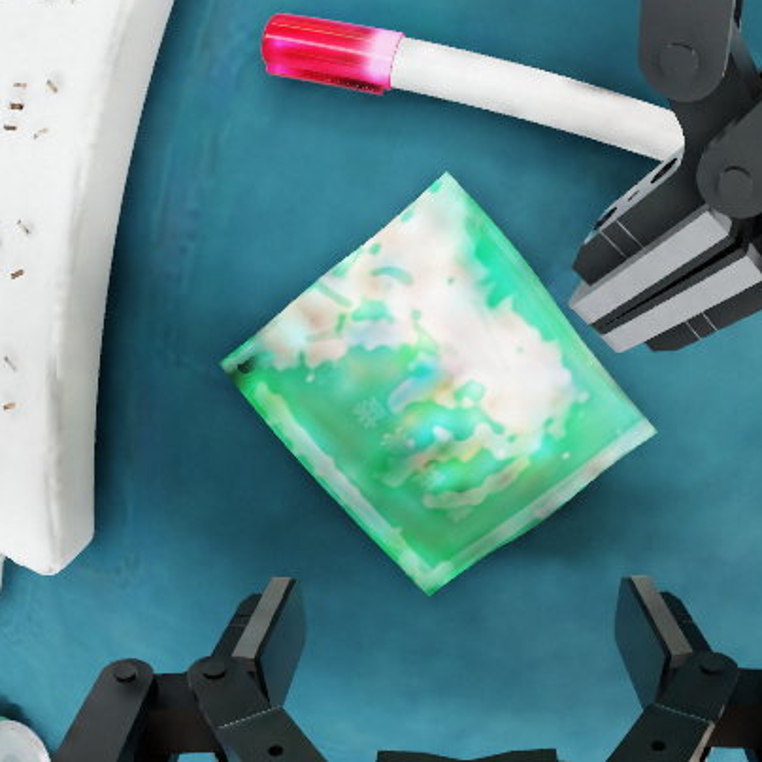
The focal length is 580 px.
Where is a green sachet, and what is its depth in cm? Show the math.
Location: (430, 353)
Opposite edges: (334, 267), (544, 518)
Apparent span = sqrt((544 - 334)^2 + (518 - 267)^2) = 327 px
True span: about 9.8 cm
Depth = focal length * true span / apparent span = 580 * 9.8 / 327 = 17.4 cm
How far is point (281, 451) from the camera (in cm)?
17.1
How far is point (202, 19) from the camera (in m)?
0.157
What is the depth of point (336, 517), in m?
0.173
